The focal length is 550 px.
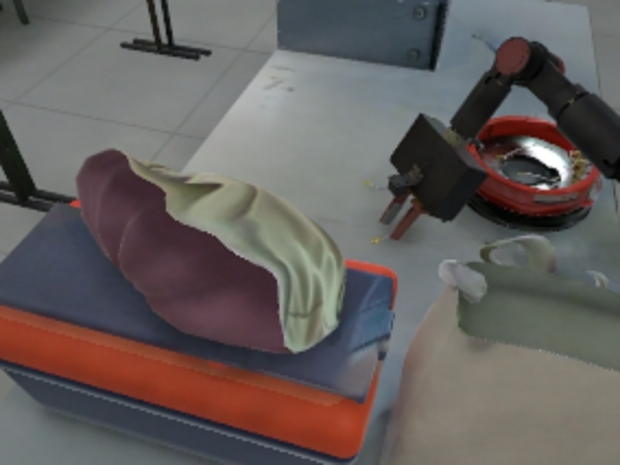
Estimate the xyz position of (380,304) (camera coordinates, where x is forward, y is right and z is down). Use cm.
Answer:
(53.5, 6.8, 7.0)

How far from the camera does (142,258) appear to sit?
0.458m

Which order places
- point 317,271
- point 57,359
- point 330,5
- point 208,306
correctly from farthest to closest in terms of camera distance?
point 330,5 → point 57,359 → point 317,271 → point 208,306

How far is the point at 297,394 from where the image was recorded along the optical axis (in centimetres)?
47.9

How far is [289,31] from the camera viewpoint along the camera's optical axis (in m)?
1.271

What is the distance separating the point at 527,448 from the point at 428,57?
0.952 m

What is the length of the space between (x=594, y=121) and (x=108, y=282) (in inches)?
22.50

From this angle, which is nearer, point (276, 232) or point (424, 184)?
point (276, 232)

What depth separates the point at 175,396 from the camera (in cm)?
49.3

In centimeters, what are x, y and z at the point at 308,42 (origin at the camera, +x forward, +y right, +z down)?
(127.6, -0.3, -43.8)

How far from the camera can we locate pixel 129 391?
20.11 inches

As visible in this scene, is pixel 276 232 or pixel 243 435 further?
pixel 243 435

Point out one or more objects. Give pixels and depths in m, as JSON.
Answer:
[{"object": "grey box", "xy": [339, 12], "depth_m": 1.207}]

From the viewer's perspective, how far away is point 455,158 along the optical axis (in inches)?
29.30

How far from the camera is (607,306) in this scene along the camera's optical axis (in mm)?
486

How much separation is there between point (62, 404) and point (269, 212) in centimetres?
34.8

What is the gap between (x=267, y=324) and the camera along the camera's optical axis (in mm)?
418

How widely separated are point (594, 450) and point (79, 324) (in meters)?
0.466
